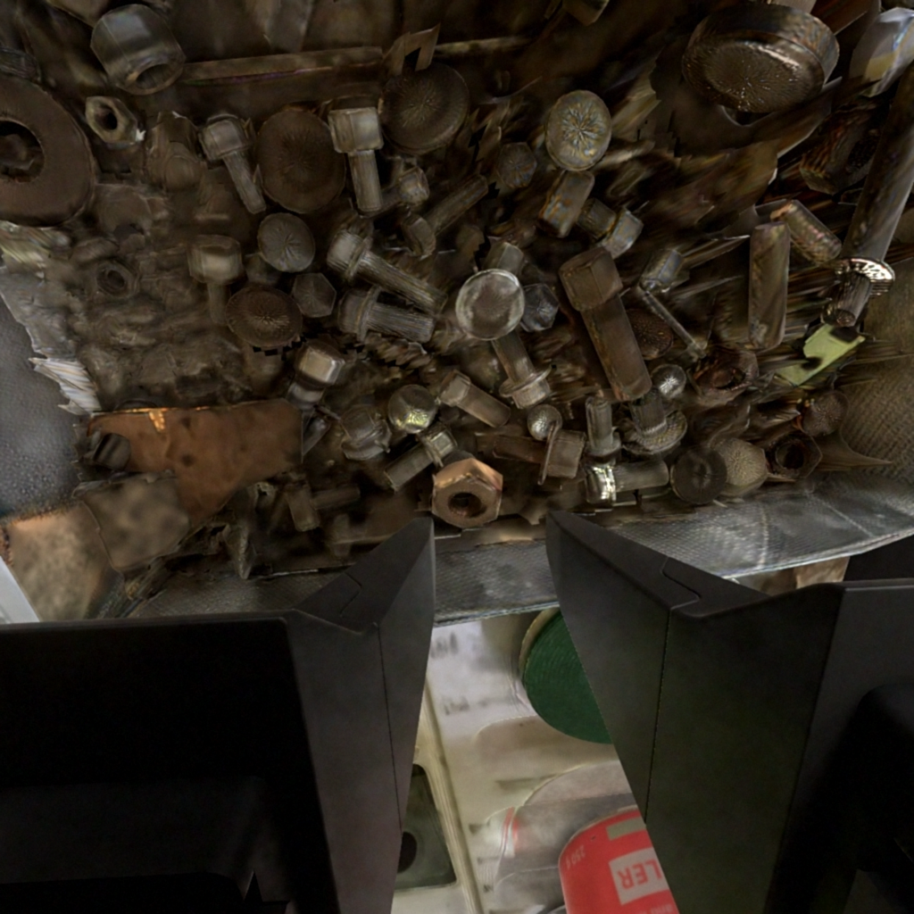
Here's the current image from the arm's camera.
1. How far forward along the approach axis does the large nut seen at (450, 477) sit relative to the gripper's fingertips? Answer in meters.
0.025 m
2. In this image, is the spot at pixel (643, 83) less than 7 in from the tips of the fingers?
Yes
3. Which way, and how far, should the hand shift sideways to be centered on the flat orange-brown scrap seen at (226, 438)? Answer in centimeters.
7.2 cm left
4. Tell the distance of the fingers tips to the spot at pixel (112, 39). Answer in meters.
0.124 m
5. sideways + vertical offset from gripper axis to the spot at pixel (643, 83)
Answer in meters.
0.030 m right; 0.094 m up
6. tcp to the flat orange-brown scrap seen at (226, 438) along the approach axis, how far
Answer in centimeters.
3.0 cm
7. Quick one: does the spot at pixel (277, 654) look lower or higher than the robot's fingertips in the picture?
Lower
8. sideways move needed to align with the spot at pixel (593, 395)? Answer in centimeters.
3.1 cm right
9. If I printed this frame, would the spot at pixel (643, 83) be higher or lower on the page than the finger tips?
Higher
